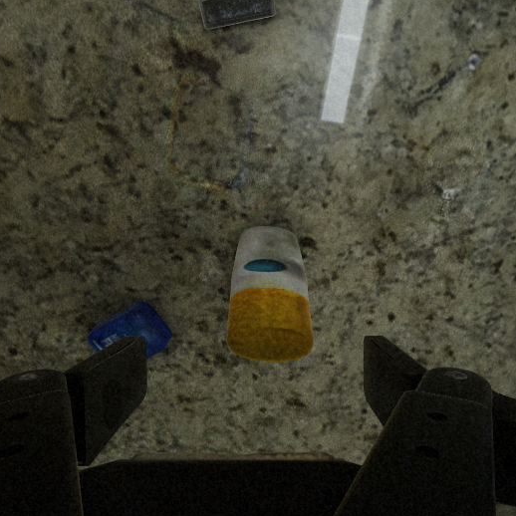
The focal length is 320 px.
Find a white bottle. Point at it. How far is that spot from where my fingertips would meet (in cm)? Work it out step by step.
Where the fingertips would meet: pixel (254, 355), depth ~ 12.1 cm
White bottle: pixel (251, 269), depth ~ 16.4 cm
Ahead = object depth - fingertip depth = 16.4 - 12.1 = 4.3 cm
Right of the fingertips ~ -0.3 cm
Down from the fingertips ~ -3.0 cm
Total distance = sqrt(ahead**2 + right**2 + down**2) = sqrt(4.3**2 + (-0.3)**2 + (-3.0)**2) = 5.3 cm
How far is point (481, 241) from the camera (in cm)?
23.4
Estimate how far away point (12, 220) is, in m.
0.23
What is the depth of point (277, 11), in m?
0.18
